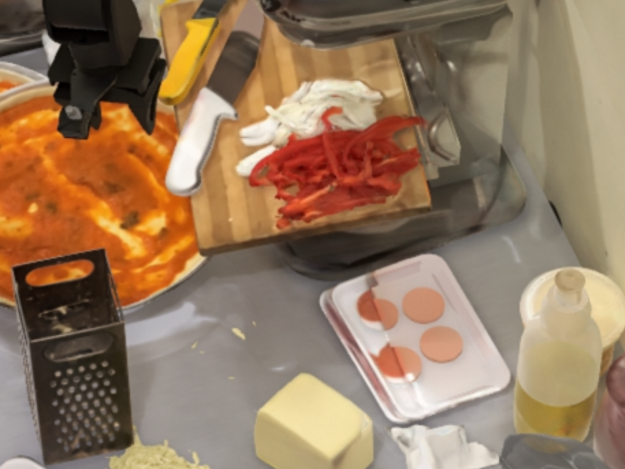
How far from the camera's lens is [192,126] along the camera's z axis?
114.62 inches

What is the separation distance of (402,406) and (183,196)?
320 millimetres

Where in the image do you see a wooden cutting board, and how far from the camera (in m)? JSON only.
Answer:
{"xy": [245, 224], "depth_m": 2.834}

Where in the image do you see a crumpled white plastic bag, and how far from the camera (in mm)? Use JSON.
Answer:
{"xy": [442, 454], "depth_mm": 2796}

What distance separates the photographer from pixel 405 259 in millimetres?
2971

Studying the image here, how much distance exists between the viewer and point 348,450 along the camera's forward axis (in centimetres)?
272.7

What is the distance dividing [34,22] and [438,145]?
551mm

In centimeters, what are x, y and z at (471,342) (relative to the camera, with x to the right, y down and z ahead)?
(16.8, 11.5, 288.6)

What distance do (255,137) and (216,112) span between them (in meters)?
0.052

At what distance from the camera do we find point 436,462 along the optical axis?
2793 mm

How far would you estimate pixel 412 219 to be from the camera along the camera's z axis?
9.770 ft

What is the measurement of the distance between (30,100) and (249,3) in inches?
10.70

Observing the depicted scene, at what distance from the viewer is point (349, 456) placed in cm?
273.8

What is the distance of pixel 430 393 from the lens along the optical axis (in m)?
2.844

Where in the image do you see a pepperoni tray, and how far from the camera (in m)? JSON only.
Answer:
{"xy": [415, 379], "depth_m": 2.851}

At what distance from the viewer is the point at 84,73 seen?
2.696 m

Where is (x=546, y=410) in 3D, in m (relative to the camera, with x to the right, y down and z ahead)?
(0.236, 0.178, 2.746)

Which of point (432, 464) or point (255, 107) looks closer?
point (432, 464)

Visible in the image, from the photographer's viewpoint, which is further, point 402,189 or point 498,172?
point 498,172

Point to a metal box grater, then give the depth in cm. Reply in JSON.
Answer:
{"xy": [43, 342], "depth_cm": 263.8}
